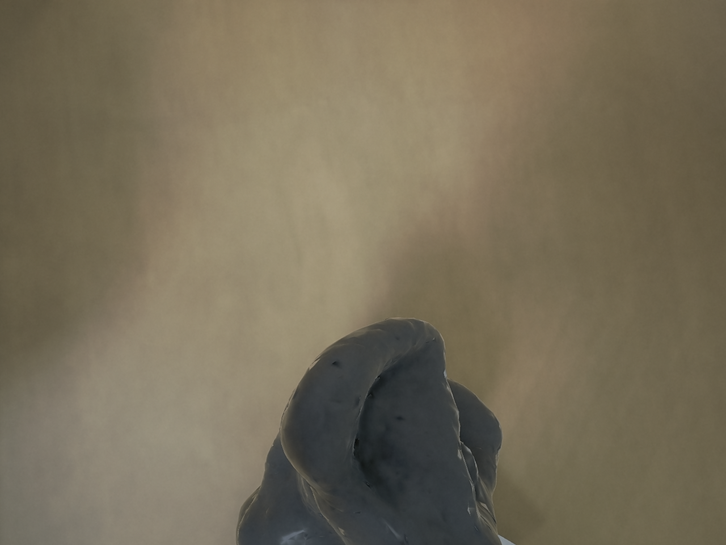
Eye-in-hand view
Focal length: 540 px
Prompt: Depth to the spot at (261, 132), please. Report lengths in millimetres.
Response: about 275 mm

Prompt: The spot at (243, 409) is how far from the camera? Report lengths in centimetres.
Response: about 26.2 cm

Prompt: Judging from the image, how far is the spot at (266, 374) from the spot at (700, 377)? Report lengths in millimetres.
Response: about 234 mm

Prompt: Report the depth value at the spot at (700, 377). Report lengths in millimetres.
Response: about 297 mm

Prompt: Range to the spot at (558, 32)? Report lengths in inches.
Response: about 11.9 in

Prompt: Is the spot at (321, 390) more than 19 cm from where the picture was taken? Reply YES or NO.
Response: NO

